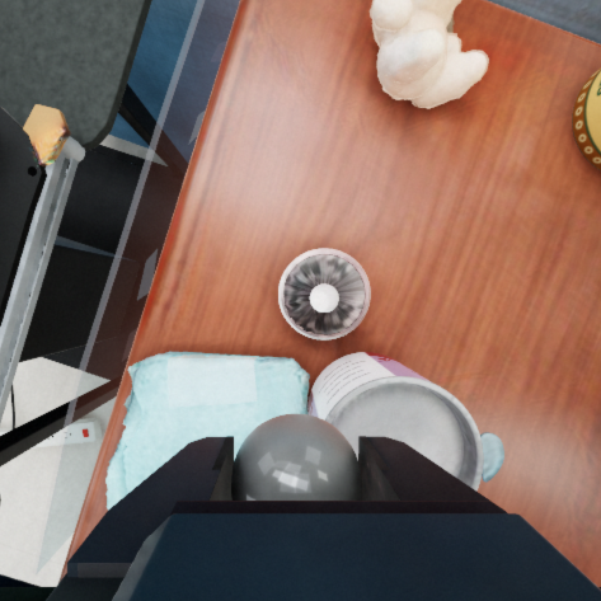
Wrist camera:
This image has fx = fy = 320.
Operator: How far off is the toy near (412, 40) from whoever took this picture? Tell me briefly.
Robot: Somewhere near 5.5 in.
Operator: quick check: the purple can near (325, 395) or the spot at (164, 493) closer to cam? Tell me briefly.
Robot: That would be the spot at (164, 493).
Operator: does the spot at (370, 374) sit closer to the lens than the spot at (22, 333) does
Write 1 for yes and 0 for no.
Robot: 1
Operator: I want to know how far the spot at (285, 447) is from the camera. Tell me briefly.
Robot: Close to 3.1 in.
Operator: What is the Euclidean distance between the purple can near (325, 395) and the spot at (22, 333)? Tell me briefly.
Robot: 8.5 in
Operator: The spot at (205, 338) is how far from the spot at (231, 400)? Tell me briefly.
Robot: About 1.5 in.
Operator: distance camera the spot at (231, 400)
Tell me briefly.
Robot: 6.7 in, roughly.
